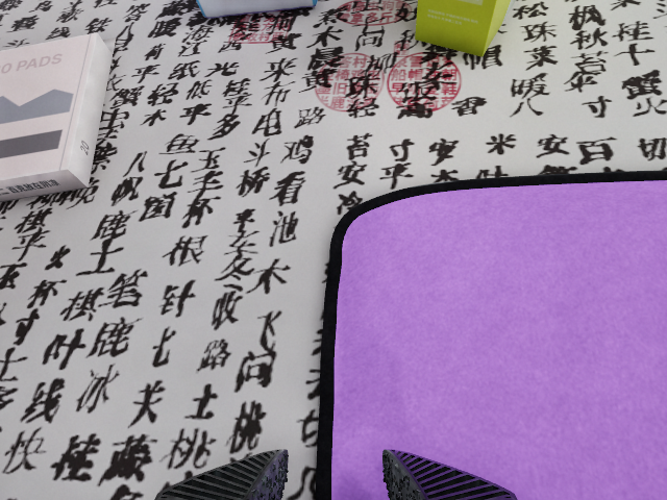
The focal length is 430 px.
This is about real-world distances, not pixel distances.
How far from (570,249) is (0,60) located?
1.332ft

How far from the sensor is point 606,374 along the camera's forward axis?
191 mm

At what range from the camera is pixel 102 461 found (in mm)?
205

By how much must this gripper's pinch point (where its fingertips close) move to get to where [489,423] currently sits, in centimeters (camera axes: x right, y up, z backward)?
(6.7, 0.5, -2.6)

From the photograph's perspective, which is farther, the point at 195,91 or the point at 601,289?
the point at 195,91

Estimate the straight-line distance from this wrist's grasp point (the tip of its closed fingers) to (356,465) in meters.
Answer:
0.030

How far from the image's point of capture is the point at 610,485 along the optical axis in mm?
173

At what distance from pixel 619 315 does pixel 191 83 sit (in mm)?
303

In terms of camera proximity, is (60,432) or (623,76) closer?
(60,432)

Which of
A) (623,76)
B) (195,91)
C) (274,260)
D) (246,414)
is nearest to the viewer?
(246,414)

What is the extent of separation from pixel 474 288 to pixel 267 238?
4.58 inches

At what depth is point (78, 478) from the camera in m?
0.203

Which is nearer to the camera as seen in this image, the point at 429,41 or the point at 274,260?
the point at 274,260

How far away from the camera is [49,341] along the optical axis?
9.31 inches

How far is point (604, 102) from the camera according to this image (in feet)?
0.858

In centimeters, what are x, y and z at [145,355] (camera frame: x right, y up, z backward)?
(-9.8, -5.5, -22.6)

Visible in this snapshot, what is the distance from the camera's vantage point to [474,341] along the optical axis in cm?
20.4

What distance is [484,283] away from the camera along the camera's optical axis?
216 mm

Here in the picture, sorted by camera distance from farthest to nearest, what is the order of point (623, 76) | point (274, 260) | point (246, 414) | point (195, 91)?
point (195, 91) > point (623, 76) > point (274, 260) > point (246, 414)

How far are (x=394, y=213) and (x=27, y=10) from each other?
387mm

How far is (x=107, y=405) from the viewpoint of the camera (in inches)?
8.52

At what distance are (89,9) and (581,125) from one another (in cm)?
39.8

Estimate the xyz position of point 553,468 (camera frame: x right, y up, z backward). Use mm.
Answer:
(91, -90, -178)

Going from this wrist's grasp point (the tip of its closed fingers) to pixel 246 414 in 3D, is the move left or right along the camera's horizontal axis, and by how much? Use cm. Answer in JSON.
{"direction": "left", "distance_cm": 4.2}

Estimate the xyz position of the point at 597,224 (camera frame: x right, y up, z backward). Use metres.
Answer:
(0.136, 0.013, -0.223)

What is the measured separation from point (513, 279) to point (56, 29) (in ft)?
1.342
